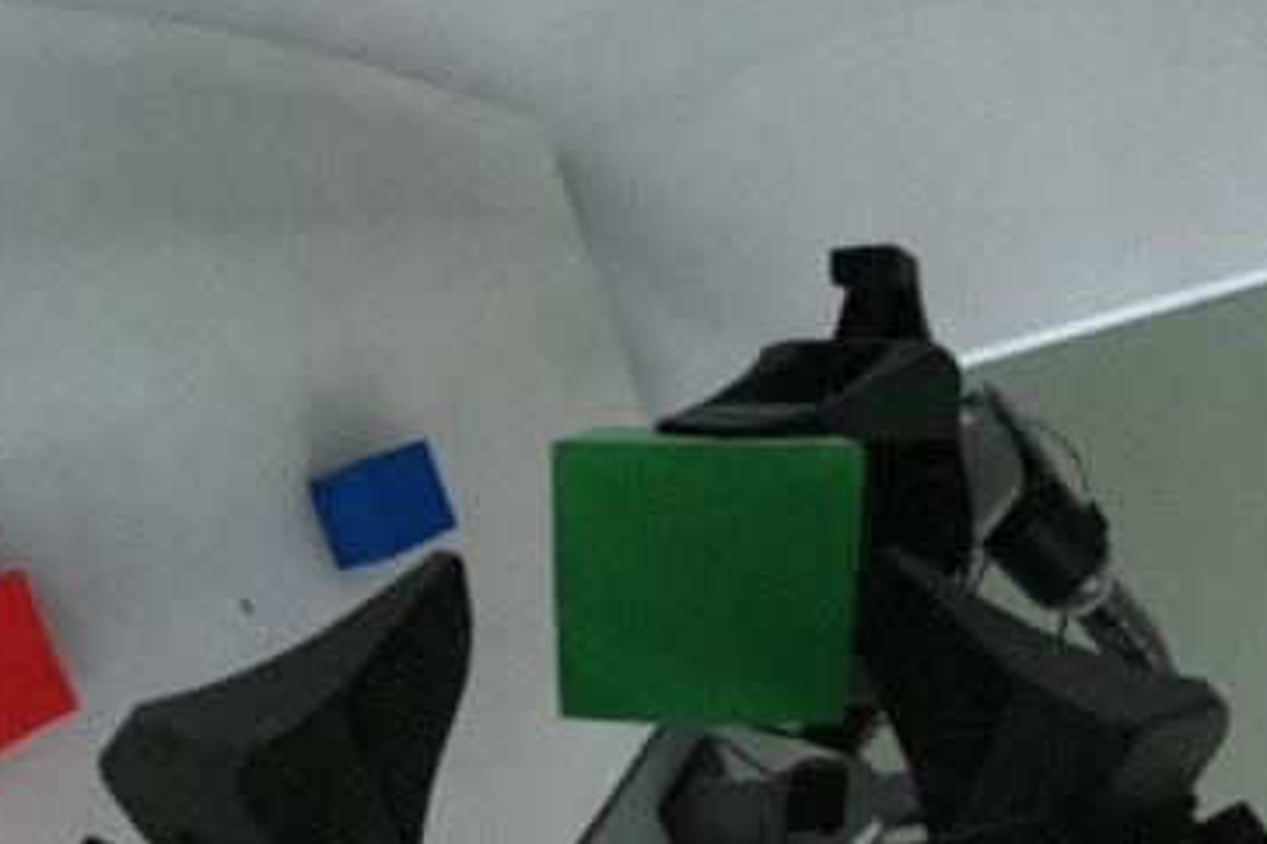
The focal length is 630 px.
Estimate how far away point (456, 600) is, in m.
0.106
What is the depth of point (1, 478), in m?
0.154
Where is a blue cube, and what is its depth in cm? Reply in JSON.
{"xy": [397, 502], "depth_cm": 28.5}
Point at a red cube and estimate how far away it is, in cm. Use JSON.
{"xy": [22, 681], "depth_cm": 11.8}
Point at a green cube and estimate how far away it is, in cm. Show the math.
Pixel: (691, 639)
Endpoints: (553, 576), (856, 576)
Size in the image = 856 − 553 = 303 px
Real size ≈ 4.9 cm
Distance from the camera = focal length × real size / size in the image = 630 × 4.9 / 303 = 10.2 cm
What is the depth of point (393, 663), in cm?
7.9
